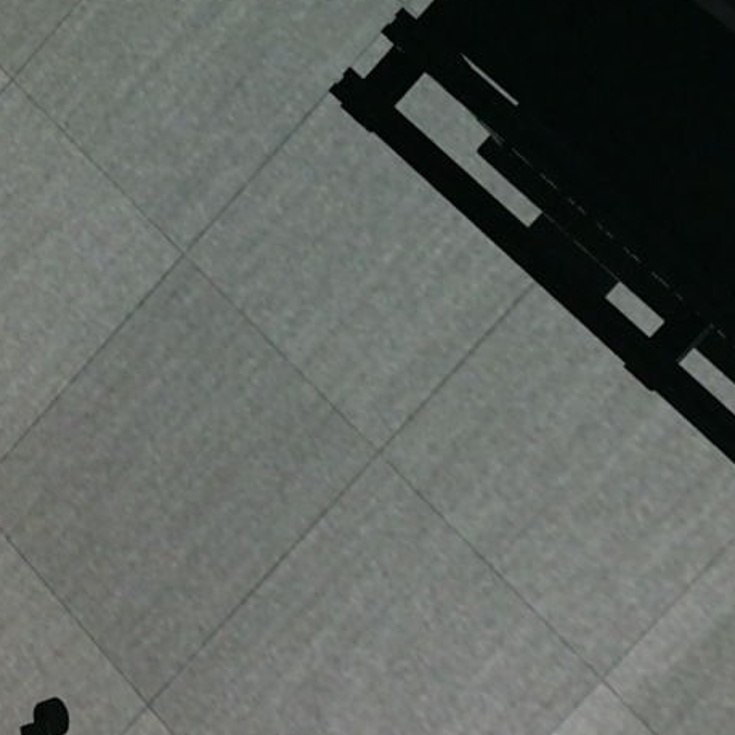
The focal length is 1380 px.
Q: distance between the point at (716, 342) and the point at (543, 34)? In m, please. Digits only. 0.53
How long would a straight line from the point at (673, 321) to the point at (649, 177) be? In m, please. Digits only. 0.13
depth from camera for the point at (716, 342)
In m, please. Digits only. 1.60
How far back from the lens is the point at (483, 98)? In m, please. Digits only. 1.21
